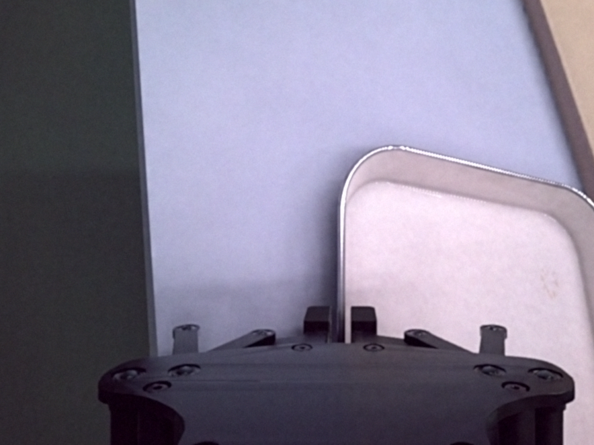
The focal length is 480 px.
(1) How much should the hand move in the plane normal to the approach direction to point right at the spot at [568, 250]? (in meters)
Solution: To center the spot at [568, 250] on the tool axis, the gripper moves 0.113 meters to the right and 0.016 meters up.
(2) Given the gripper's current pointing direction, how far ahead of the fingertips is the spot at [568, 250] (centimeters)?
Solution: 8.0 centimeters along the approach axis.
